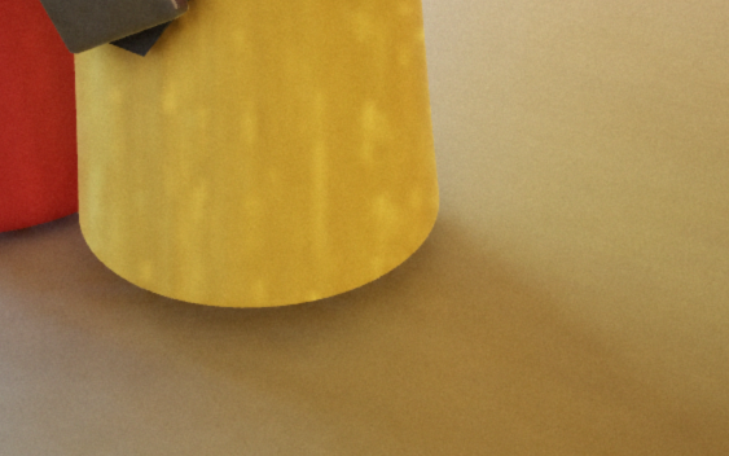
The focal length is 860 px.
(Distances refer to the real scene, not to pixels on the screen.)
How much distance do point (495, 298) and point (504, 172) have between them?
0.051 meters

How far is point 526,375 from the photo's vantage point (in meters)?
0.160

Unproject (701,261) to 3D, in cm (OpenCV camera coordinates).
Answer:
(7.5, 0.7, 19.2)

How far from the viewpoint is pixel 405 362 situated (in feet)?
0.532

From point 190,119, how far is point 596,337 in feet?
0.291

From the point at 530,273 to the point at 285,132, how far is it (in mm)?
71

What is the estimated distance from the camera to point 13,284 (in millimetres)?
177

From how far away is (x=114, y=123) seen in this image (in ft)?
0.479

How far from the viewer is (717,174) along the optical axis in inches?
8.79

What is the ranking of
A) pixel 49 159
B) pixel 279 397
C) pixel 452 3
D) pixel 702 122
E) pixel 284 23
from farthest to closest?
pixel 452 3
pixel 702 122
pixel 49 159
pixel 279 397
pixel 284 23

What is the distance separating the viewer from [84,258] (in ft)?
0.608

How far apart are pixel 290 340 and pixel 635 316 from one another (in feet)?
0.229

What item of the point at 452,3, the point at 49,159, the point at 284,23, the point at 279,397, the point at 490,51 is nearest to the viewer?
the point at 284,23

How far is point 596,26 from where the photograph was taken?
30.5 centimetres

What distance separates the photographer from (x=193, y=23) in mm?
131

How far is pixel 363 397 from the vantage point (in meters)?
0.154

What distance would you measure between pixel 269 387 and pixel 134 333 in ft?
0.101

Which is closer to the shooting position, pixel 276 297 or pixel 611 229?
pixel 276 297

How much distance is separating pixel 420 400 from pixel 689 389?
0.050m

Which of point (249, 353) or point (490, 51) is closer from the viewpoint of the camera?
point (249, 353)

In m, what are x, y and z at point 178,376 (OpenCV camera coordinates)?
(-0.034, 0.027, 0.157)

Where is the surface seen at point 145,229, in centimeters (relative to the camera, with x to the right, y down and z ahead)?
(-3.9, 0.0, 15.2)

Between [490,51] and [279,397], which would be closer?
[279,397]
